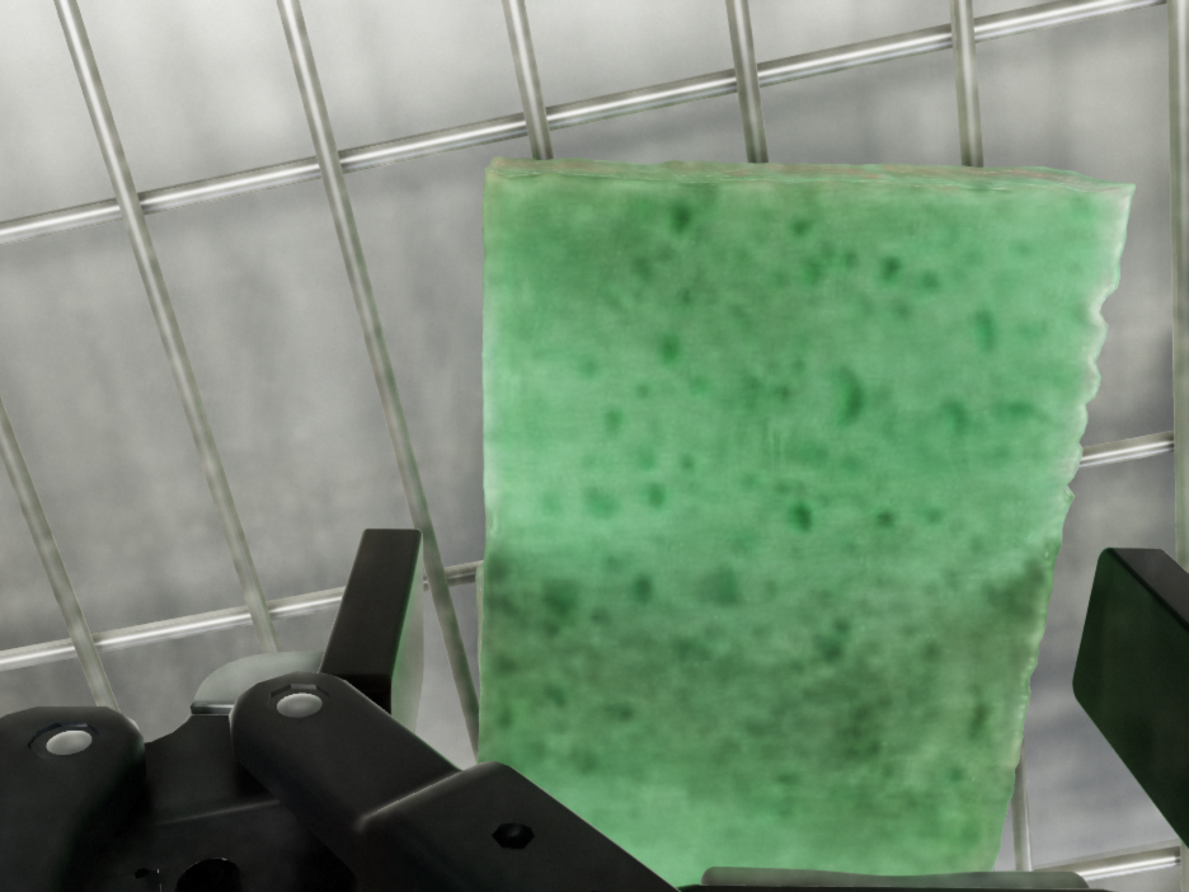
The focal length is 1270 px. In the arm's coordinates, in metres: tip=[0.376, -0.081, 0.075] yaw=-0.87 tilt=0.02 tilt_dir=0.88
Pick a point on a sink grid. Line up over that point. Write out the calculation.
Sink grid: at (45, 223)
Spot straight below the gripper: (725, 524)
Gap right in the picture ≈ -0.093 m
Gap up in the picture ≈ 0.040 m
Picture right, in the arm's axes = (cos(yaw), sin(yaw)) = (cos(-0.87), sin(-0.87)) = (0.645, -0.764)
Picture up, in the arm's axes = (-sin(yaw), cos(yaw)) = (0.764, 0.645)
Move = gap right * picture right + gap up * picture up = -0.093 * (0.645, -0.764) + 0.040 * (0.764, 0.645) = (-0.029, 0.097) m
Goal = tip + move = (0.376, -0.081) + (-0.029, 0.097) = (0.347, 0.016) m
Distance to move = sqrt((-0.029)^2 + 0.097^2) = 0.101 m
Lined up already (within 0.02 m)? 0.101 >= 0.02, so no
